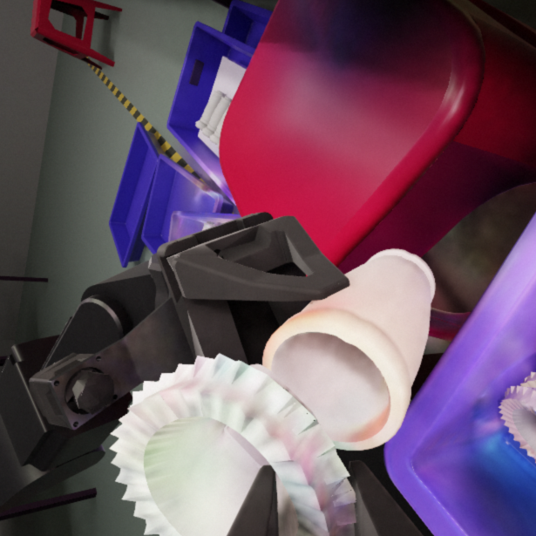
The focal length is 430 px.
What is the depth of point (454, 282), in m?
0.834
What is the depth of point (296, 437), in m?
0.088
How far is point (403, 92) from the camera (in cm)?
38.0
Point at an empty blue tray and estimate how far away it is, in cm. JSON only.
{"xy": [156, 157], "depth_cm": 190.2}
